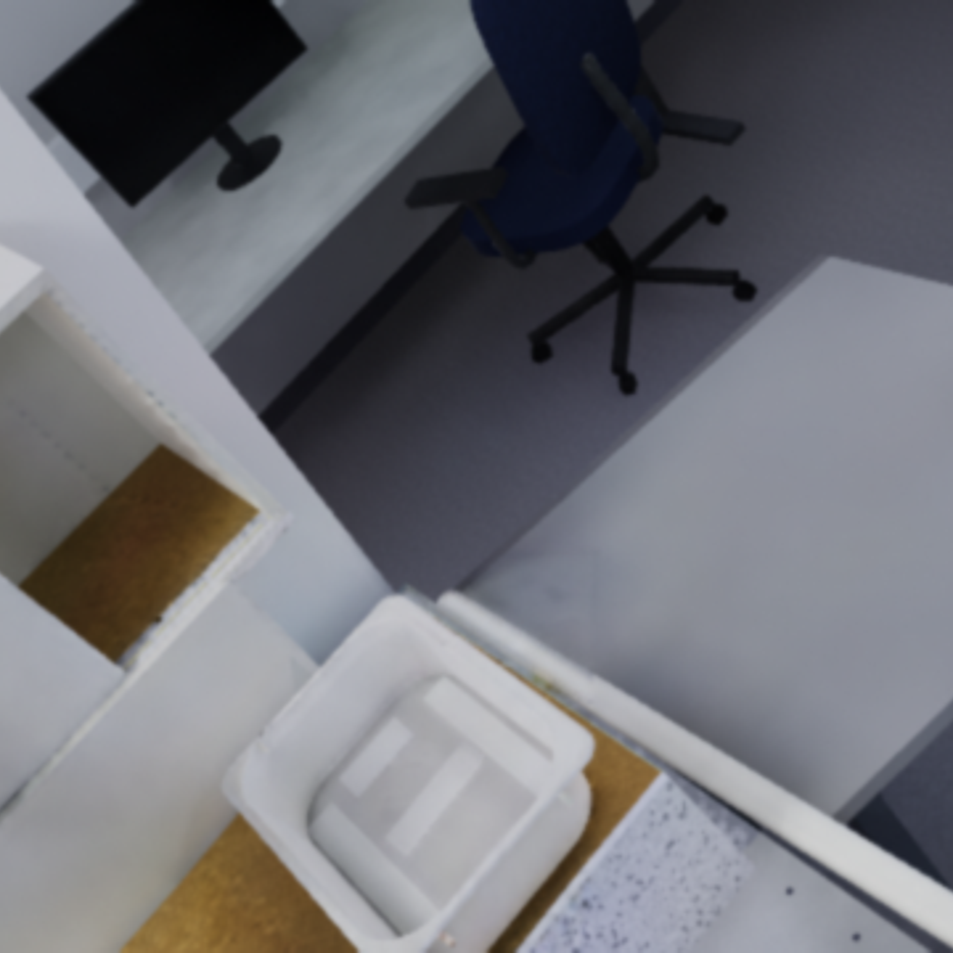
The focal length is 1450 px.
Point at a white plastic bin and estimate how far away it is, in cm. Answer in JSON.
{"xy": [369, 784], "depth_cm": 164.6}
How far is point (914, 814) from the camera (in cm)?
244.1
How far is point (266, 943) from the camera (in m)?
1.573
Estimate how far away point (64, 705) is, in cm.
156.4
